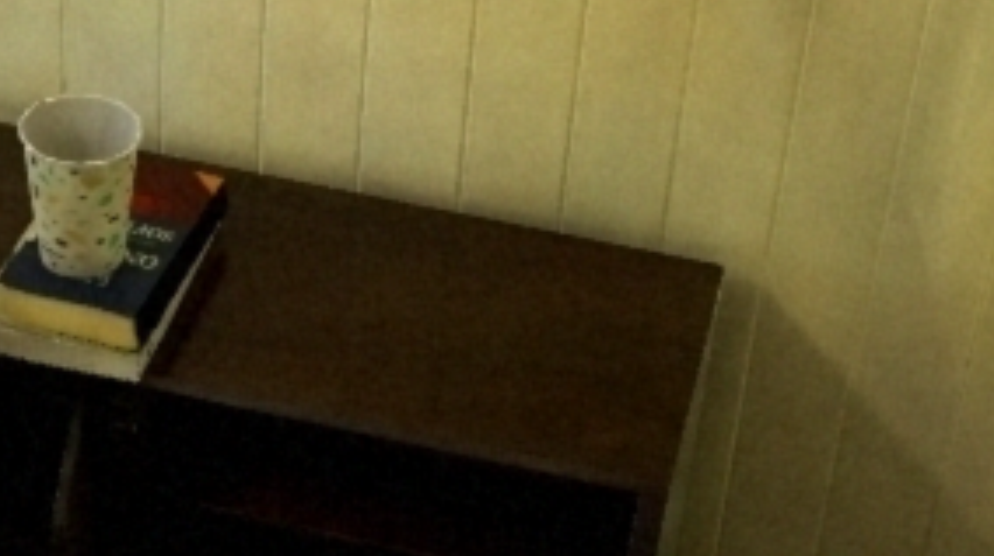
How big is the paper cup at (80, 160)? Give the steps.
True span ≈ 13.0 cm
Edges: (80, 95), (80, 276)
Span in pixels = 276 - 95 = 181 px
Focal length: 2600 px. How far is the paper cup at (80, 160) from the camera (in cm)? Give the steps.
Distance from the camera = focal length · true span / span in pixels = 2600 · 13.0 / 181 = 186.7 cm
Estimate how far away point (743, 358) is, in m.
2.10
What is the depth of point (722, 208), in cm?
203.1
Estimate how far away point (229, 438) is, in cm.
199.8
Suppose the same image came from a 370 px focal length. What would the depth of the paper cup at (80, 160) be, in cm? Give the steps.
Distance from the camera = focal length · true span / span in pixels = 370 · 13.0 / 181 = 26.6 cm
